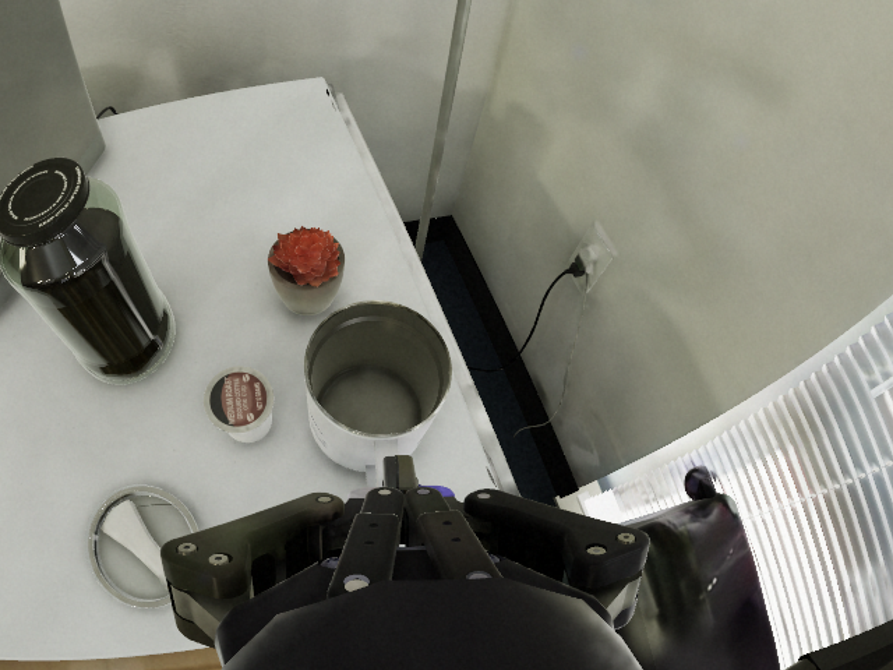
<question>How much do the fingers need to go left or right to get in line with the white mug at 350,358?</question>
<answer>Left: 2.9 centimetres</answer>
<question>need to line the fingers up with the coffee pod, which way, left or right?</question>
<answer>Left</answer>
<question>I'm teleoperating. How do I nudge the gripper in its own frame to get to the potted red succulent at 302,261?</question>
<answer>Left: 6.5 centimetres, up: 9.6 centimetres, forward: 17.3 centimetres</answer>
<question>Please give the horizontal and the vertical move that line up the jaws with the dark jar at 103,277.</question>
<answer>Left: 17.5 centimetres, up: 8.4 centimetres</answer>
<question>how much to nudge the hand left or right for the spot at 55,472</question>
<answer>Left: 26.4 centimetres</answer>
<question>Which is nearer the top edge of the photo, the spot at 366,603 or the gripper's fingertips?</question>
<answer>The gripper's fingertips</answer>
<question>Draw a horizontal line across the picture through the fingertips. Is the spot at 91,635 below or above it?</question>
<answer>Below</answer>
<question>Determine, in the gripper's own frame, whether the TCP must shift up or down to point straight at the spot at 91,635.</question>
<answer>Down</answer>
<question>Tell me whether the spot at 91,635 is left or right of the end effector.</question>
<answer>Left</answer>
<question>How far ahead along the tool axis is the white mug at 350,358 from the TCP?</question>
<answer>Roughly 17.7 centimetres</answer>
